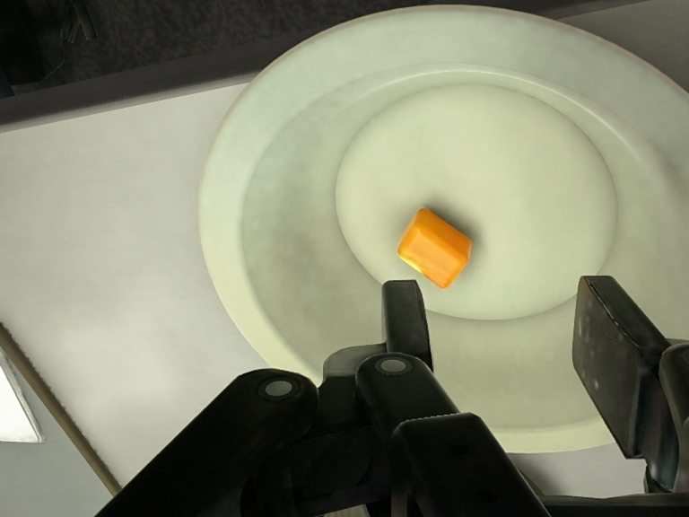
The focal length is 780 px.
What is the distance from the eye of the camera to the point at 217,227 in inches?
9.15

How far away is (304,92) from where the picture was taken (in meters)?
0.197

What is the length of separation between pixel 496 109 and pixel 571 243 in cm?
5.2

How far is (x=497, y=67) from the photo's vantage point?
0.181 meters

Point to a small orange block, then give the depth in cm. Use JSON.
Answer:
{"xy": [433, 261], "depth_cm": 24.9}

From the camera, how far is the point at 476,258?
26.0 centimetres

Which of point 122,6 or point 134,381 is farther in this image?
point 122,6

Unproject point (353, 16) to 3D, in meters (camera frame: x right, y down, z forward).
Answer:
(0.012, -0.309, 0.998)

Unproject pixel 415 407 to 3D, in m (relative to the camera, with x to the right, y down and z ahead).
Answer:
(0.010, 0.021, 0.112)

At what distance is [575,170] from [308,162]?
80mm

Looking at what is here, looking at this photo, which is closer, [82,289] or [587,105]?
[587,105]

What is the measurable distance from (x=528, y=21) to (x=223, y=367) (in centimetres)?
20.4

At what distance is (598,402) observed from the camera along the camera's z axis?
0.505 feet

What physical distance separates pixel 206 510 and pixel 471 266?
0.592 feet

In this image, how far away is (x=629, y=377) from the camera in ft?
0.452

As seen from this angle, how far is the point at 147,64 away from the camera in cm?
110.9

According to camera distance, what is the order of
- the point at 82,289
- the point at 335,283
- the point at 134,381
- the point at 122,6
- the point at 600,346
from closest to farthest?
the point at 600,346
the point at 335,283
the point at 82,289
the point at 134,381
the point at 122,6

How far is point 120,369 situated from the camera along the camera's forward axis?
0.343 metres
